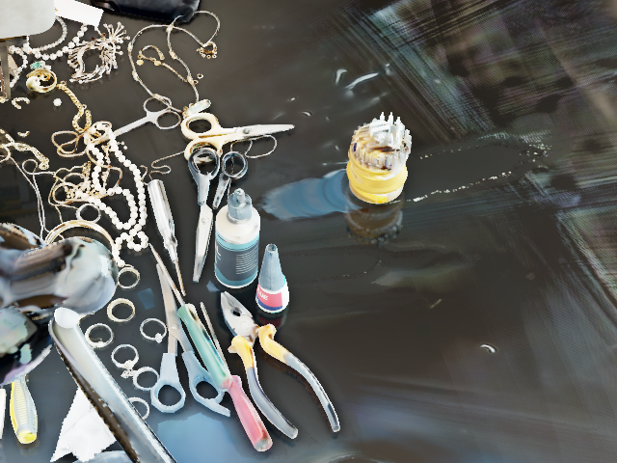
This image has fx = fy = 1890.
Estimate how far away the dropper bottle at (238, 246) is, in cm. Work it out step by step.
Physical span ≈ 3.8 cm
Edge pixels: (215, 245), (258, 247)
Span in the image = sqrt((258 - 215)^2 + (247 - 245)^2) = 43 px
Depth = focal length * physical span / span in the image = 1890 * 3.8 / 43 = 167.0 cm
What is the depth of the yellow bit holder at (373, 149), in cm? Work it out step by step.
Physical span ≈ 5.5 cm
Edge pixels: (348, 153), (405, 161)
Span in the image = sqrt((405 - 348)^2 + (161 - 153)^2) = 58 px
Depth = focal length * physical span / span in the image = 1890 * 5.5 / 58 = 179.2 cm
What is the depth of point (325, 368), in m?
1.669
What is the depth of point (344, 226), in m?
1.765
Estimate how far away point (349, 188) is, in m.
1.793
